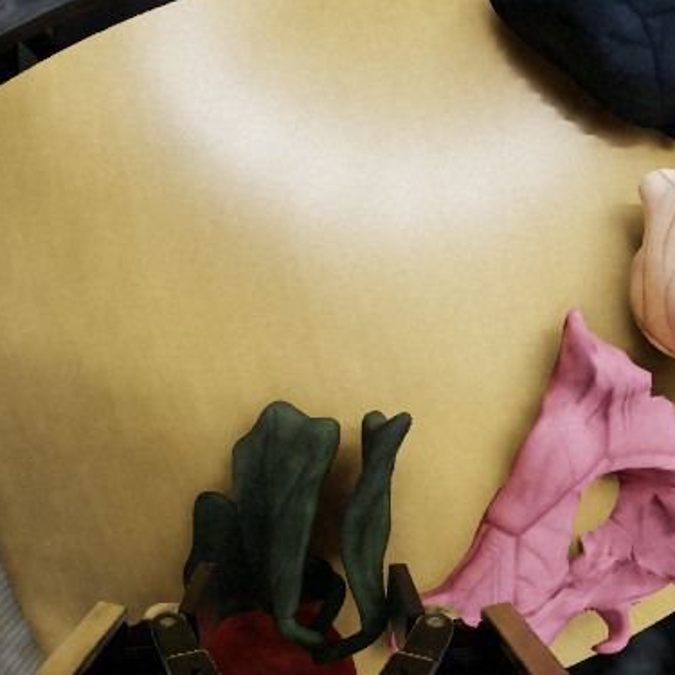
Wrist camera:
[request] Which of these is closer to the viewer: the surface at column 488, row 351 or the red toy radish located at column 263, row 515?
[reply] The red toy radish located at column 263, row 515
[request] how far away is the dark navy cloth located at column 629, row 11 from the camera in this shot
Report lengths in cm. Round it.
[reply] 14 centimetres
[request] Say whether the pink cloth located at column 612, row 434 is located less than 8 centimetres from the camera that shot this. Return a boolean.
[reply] False
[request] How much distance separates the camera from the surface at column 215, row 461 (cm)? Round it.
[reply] 21 centimetres
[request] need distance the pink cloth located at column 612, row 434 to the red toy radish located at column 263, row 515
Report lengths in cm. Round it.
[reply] 16 centimetres
